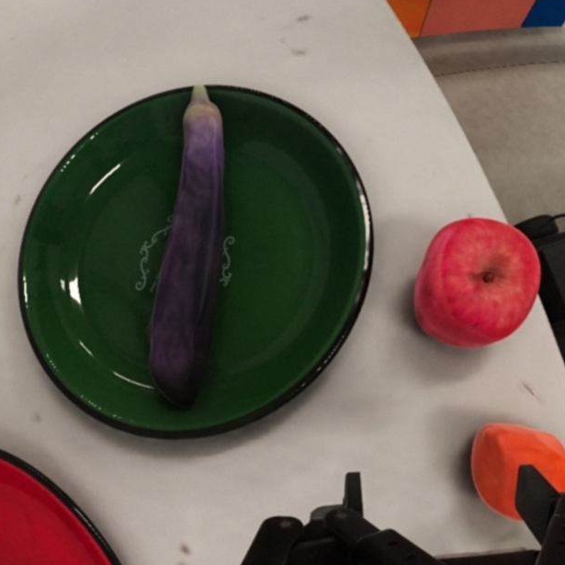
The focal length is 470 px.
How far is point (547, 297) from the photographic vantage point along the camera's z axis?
25.94 inches

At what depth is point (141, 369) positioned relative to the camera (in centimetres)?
27.9

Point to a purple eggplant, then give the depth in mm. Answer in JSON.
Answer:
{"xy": [177, 361], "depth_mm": 247}

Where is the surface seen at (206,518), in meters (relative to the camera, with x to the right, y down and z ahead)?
(-0.051, 0.141, 0.256)

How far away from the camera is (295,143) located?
296 millimetres

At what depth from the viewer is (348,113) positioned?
319 millimetres

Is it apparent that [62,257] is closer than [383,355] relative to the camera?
No

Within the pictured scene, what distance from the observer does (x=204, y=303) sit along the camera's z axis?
25.8cm

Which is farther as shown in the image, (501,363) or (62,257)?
(62,257)

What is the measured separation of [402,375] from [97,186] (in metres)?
0.24

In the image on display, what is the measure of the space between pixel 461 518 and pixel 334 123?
0.913 ft

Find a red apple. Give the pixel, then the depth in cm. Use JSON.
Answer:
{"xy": [476, 258], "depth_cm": 22.2}

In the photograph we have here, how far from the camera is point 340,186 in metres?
0.28

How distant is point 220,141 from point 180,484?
0.700ft

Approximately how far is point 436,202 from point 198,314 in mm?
170

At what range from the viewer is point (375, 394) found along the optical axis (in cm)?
26.9

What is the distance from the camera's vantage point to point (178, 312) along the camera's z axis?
0.846 ft

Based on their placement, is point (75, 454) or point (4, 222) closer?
point (75, 454)

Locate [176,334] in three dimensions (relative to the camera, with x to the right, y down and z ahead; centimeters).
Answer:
(-5.9, 2.8, 25.3)
